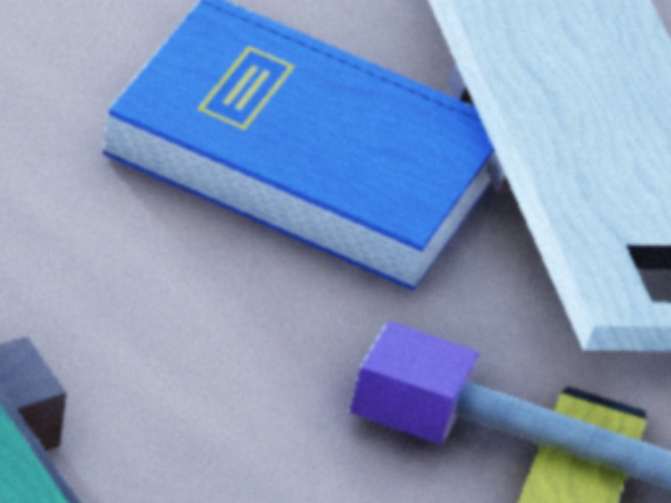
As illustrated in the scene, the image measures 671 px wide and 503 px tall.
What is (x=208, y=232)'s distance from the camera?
1.223 m

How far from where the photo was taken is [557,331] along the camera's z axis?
121.2 cm

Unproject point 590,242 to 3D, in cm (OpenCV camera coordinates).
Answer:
(7.4, -0.3, 119.9)

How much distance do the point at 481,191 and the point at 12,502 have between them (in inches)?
9.08

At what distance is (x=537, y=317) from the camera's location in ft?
3.987

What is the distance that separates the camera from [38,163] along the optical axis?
4.049ft

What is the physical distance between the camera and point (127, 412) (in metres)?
1.166

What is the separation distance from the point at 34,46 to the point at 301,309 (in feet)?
0.433

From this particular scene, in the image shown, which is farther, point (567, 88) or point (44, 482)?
point (567, 88)

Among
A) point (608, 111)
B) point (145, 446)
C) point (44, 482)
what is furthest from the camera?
point (608, 111)

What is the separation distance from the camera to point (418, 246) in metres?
1.203

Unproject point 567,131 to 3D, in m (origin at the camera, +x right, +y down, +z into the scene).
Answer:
(0.069, -0.036, 1.234)

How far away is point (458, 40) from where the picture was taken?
4.126ft

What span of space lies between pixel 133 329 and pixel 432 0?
0.517ft

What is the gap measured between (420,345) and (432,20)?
0.532ft

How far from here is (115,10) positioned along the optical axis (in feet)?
4.223

